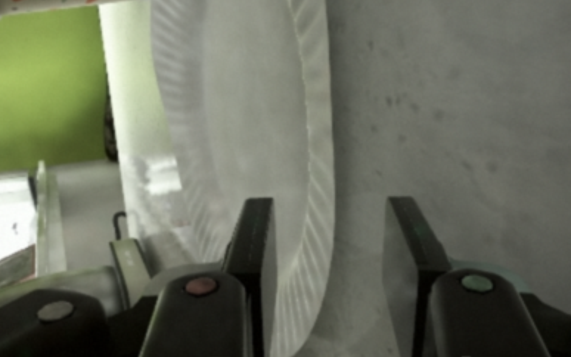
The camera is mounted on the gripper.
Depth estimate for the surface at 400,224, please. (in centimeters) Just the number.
9.9
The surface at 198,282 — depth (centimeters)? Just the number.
7.4
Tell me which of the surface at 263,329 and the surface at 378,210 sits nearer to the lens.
surface at 263,329
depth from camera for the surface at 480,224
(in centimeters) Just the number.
11.8
